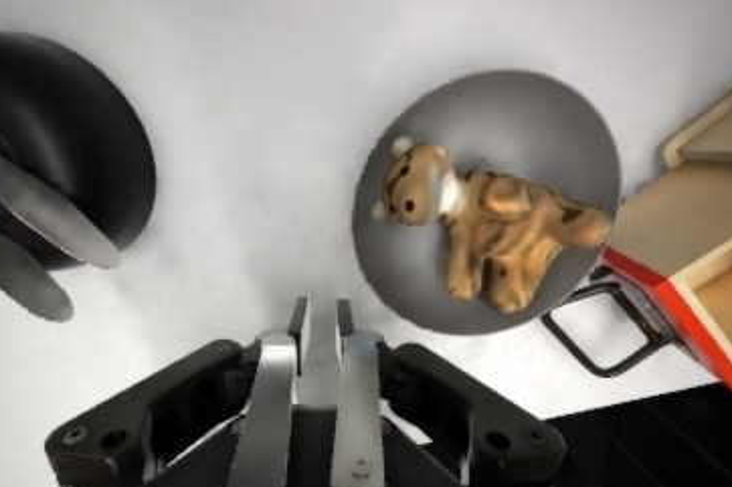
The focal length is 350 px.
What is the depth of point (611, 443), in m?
1.366
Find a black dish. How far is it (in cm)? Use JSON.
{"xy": [61, 122], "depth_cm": 21.0}
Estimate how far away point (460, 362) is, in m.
0.339
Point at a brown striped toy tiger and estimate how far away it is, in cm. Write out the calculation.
Location: (530, 241)
Edge pixels: (455, 298), (507, 173)
Size in the image = √((507 − 455)² + (298 − 173)²) = 135 px
True size ≈ 8.6 cm
Depth = focal length × true size / size in the image = 350 × 8.6 / 135 = 22.3 cm
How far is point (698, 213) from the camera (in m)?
0.226
